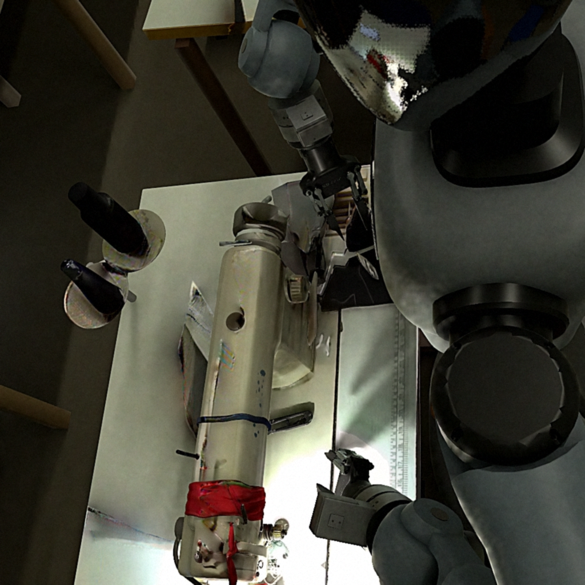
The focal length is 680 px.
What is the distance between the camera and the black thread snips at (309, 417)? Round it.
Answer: roughly 104 centimetres
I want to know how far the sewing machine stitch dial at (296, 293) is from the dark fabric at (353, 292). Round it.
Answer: roughly 15 centimetres
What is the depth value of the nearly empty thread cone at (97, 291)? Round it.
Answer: roughly 100 centimetres
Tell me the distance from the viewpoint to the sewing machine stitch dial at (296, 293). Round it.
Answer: roughly 98 centimetres
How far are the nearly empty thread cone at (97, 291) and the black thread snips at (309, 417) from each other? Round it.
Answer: roughly 37 centimetres
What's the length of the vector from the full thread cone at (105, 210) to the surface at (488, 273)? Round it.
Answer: roughly 66 centimetres
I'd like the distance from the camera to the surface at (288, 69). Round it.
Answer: roughly 85 centimetres
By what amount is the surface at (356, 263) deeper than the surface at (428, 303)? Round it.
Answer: roughly 56 centimetres
